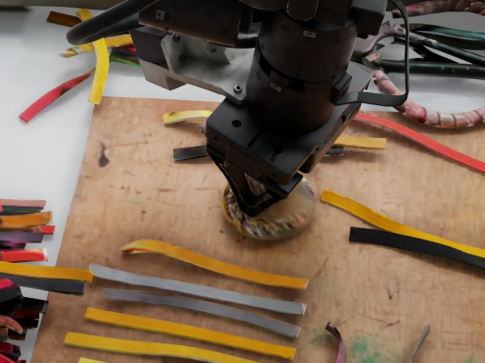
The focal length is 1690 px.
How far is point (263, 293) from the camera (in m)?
1.106
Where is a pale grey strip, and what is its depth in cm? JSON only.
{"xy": [136, 280], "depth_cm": 111.3}
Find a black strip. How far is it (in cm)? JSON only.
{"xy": [178, 152], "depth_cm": 118.4}
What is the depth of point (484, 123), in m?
1.199
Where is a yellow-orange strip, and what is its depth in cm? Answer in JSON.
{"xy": [372, 215], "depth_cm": 114.1}
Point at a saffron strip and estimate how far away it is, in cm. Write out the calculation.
Location: (101, 315)
Endpoints: (85, 312), (294, 353)
Size in the image = √((294 - 85)² + (353 - 312)²) = 213 px
Physical size ≈ 13.9 cm
Distance from the camera = focal length · physical size / size in the image = 1690 · 13.9 / 213 = 110.3 cm
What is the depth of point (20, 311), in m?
1.092
